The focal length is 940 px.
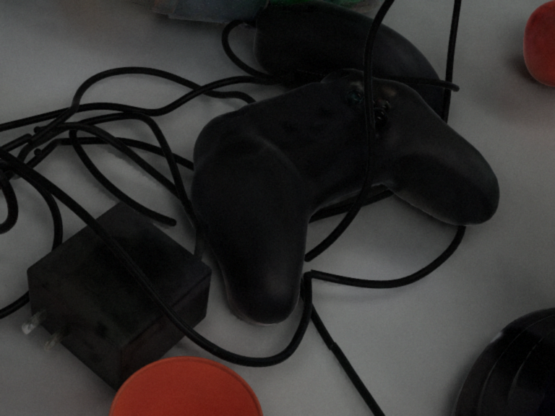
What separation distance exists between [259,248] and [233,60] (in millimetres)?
171

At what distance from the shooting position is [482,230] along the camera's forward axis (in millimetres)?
491

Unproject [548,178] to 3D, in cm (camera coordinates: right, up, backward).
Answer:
(15.2, 1.7, -52.5)

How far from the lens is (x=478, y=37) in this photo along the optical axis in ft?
2.00

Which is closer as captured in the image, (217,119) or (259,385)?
(259,385)

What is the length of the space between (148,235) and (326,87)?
0.13 metres

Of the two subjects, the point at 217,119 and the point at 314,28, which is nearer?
the point at 217,119

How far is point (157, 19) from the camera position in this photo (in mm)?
577

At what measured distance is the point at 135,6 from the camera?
0.58 m

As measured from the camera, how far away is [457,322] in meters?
0.45

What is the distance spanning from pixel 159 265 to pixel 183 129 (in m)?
0.13

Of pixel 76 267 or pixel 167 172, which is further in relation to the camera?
pixel 167 172

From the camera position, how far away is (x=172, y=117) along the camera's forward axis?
0.52 meters

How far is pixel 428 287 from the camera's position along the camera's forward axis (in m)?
0.46

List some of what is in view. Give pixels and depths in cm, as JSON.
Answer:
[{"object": "black game controller", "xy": [245, 149], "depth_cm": 42.6}, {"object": "black cable", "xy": [248, 360], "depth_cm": 38.0}]

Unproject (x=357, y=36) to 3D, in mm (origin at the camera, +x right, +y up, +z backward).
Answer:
(45, 96, -524)

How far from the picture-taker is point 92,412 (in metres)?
0.39

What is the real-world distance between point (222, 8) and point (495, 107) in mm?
173
